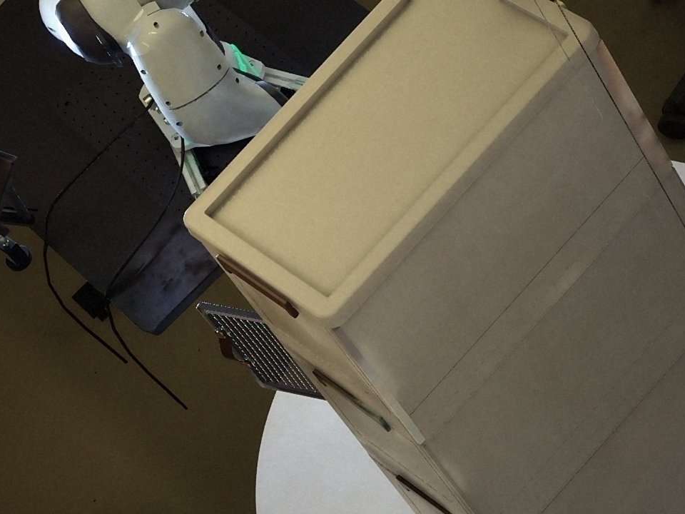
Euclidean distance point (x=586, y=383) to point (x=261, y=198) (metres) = 0.50
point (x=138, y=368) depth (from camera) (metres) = 5.56
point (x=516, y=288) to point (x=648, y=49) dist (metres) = 2.00
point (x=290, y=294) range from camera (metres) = 3.41
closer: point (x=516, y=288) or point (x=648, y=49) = point (x=516, y=288)
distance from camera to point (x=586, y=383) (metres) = 3.72
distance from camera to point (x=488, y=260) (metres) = 3.50
